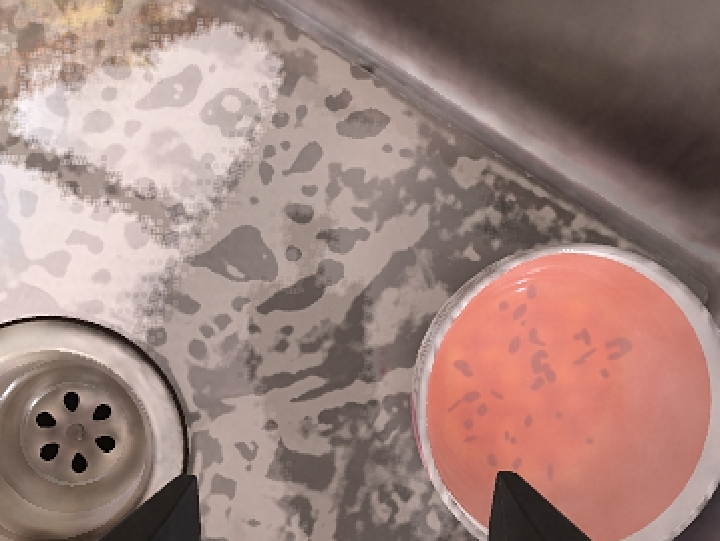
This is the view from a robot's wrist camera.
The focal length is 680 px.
How far off is the small bowl at 616,369 from the point at 9,338, in cm? Answer: approx. 25.6 cm
Distance from camera to the small bowl at 616,369: does it exceed 72 cm? Reply YES or NO. Answer: NO
How much distance lies between the point at 608,137 and the point at 542,501, point to point, in cm? Answer: approx. 19.0 cm
Depth of the point at 608,137 from the viewer, in cm? Answer: approx. 25.3 cm
Which of the point at 137,539 or the point at 182,449 is the shorter distance from the camera? Answer: the point at 137,539
What distance separates the point at 604,53 from the camera, in cm? Answer: approx. 20.2 cm
From where this photo was taken, how far away is the point at 9,338, in cm? Answer: approx. 28.3 cm
Straight-line distance, the point at 182,449 to the point at 137,539, in cm? Answer: approx. 21.7 cm
